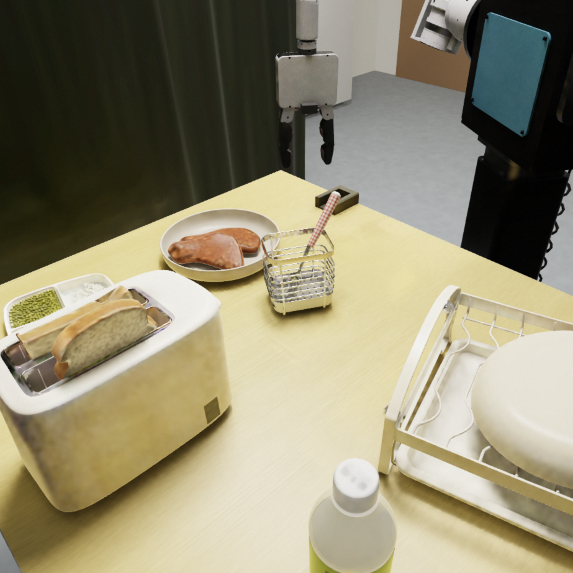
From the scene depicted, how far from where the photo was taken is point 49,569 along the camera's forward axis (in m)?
0.513

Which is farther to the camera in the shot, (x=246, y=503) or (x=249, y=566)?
(x=246, y=503)

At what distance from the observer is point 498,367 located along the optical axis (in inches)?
22.60

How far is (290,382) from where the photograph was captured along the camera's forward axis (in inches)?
27.45

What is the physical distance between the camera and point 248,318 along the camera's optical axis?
0.807 metres

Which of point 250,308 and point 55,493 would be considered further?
point 250,308

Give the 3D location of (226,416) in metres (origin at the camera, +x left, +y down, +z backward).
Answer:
(0.075, 0.161, -0.656)

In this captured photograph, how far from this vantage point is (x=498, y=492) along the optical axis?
0.544 metres

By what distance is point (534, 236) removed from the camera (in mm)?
1129

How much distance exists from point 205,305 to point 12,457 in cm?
29.8

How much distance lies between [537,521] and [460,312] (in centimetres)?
34.4

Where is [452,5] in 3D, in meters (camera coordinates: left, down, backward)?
(-0.378, -0.637, -1.193)

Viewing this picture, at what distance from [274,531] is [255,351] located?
26.7 centimetres

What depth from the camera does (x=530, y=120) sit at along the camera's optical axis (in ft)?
3.035

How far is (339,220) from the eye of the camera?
103.8 centimetres

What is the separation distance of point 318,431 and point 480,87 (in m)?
0.805
